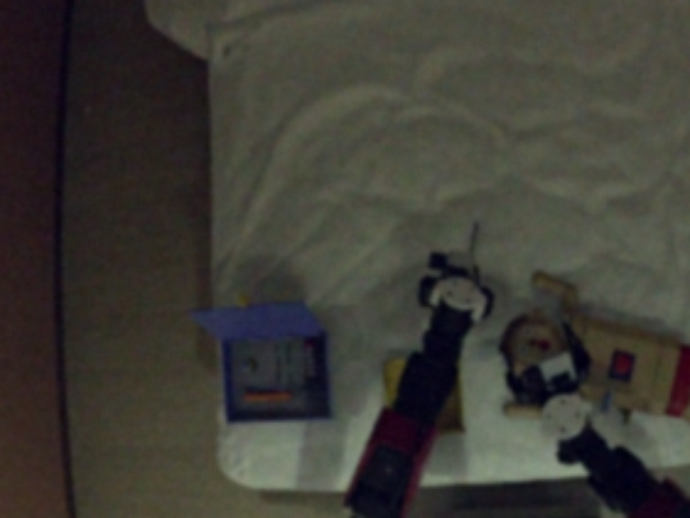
Question: What's the distance to the spot at pixel (33,219) from the camera position?
Answer: Estimated at 1.82 meters.

Question: Report the depth value at the case at pixel (288,332).
Answer: 1.11 meters or so.

Question: The spot at pixel (192,160) is how far from the camera?
Answer: I'd say 1.90 meters.

Question: Which is farther out, the manikin at pixel (656,357) or the spot at pixel (60,94)?
Answer: the spot at pixel (60,94)

